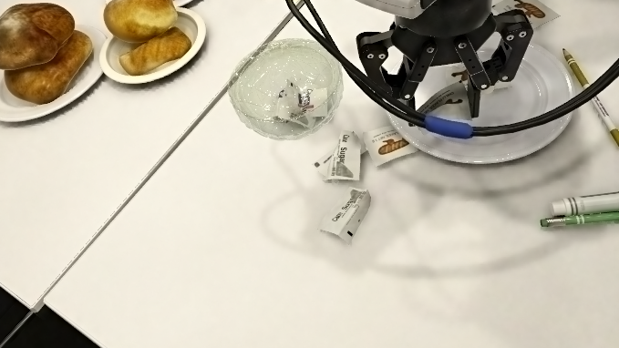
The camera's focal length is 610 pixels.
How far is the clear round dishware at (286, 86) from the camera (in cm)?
61.8
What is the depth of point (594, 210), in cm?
51.6
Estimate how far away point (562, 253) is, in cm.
50.7
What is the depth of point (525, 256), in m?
0.513
